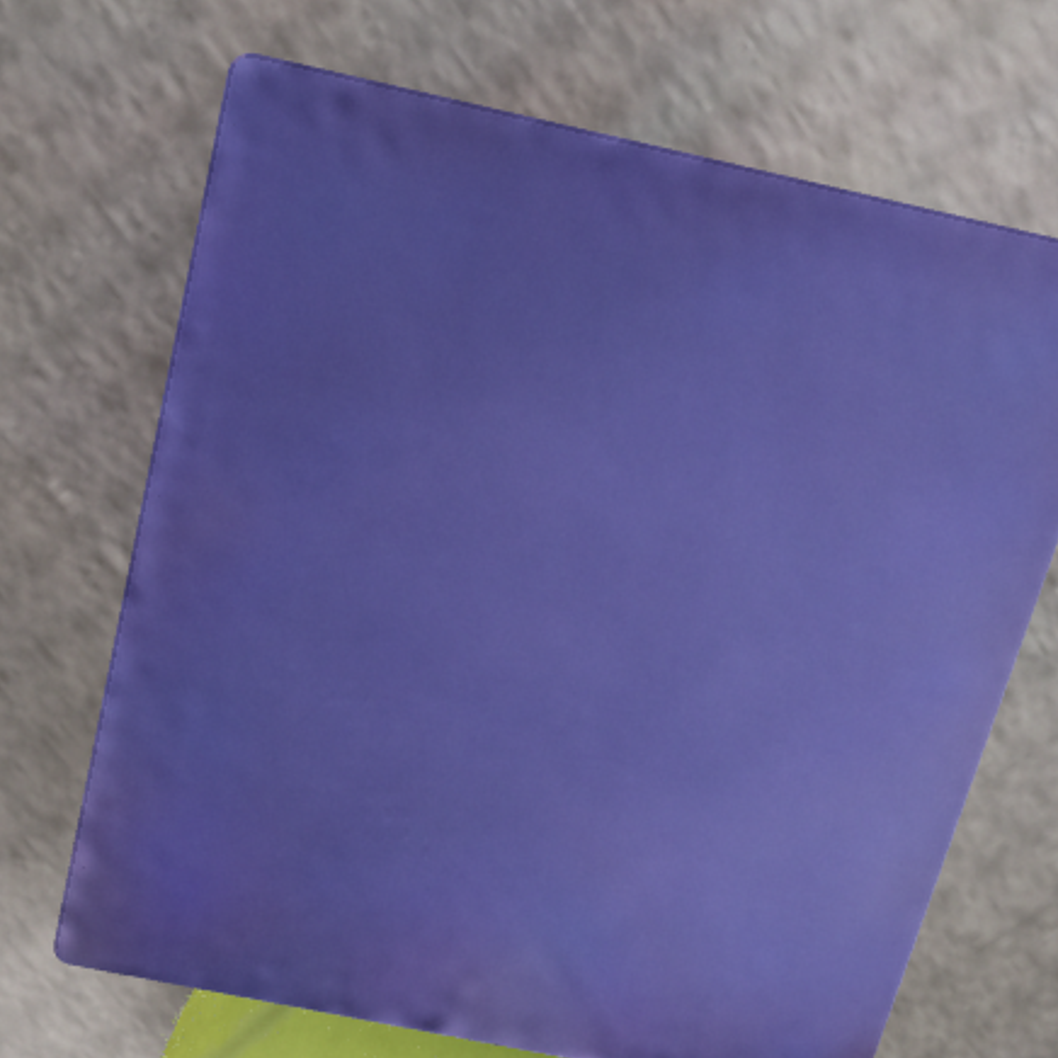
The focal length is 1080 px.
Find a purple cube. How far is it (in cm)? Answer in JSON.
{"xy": [685, 789], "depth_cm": 8.5}
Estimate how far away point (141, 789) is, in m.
0.085
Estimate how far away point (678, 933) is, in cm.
8.8
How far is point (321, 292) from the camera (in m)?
0.077
